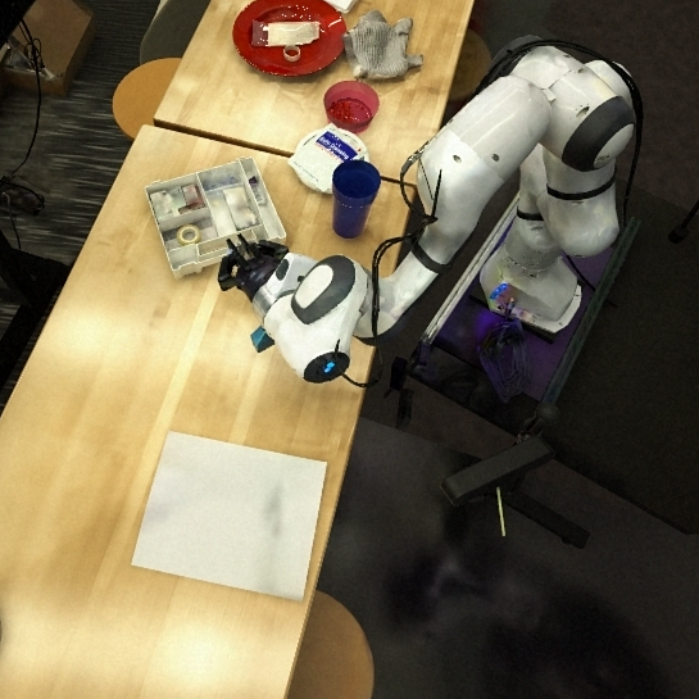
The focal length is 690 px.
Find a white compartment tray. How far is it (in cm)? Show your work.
Location: (225, 210)
Edge pixels: (159, 232), (269, 196)
Span in pixels = √((269 - 159)² + (232 - 196)²) = 116 px
True span ≈ 22.9 cm
Depth = focal length · true span / span in pixels = 690 · 22.9 / 116 = 136.2 cm
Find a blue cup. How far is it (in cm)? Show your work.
Location: (359, 180)
Edge pixels: (333, 198), (375, 198)
Span in pixels = 375 - 333 = 42 px
True span ≈ 7.5 cm
Depth = focal length · true span / span in pixels = 690 · 7.5 / 42 = 123.2 cm
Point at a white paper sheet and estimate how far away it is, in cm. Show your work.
Location: (214, 517)
Edge pixels: (149, 498), (315, 532)
Span in pixels = √((315 - 149)² + (532 - 498)²) = 169 px
True span ≈ 28.0 cm
Depth = focal length · true span / span in pixels = 690 · 28.0 / 169 = 114.3 cm
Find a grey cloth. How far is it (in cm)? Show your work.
Location: (373, 58)
Edge pixels: (346, 55), (409, 36)
Span in pixels = √((409 - 346)² + (55 - 36)²) = 66 px
True span ≈ 15.6 cm
Depth = focal length · true span / span in pixels = 690 · 15.6 / 66 = 163.1 cm
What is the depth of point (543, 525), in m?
1.976
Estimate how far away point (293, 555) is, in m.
1.109
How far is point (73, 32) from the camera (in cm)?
266.3
